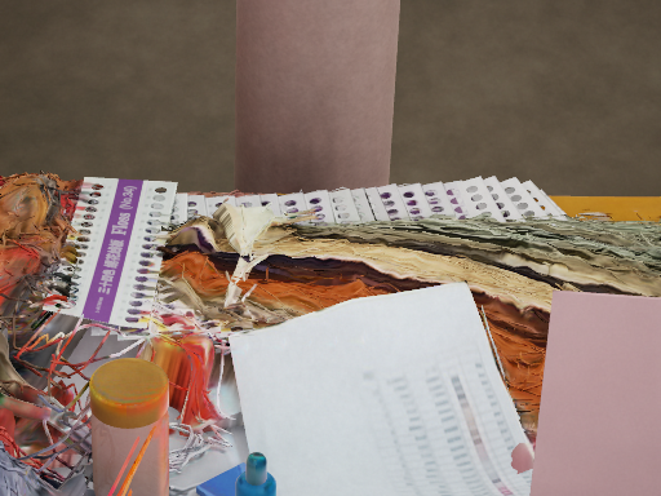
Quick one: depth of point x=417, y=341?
Somewhere near 1.80 m.

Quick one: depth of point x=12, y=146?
3.18 m.

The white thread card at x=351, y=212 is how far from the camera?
The camera is 1.98 m from the white thread card at x=351, y=212.

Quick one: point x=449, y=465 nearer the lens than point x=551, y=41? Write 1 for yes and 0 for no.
1

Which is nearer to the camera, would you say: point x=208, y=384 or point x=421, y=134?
It looks like point x=208, y=384 is nearer.

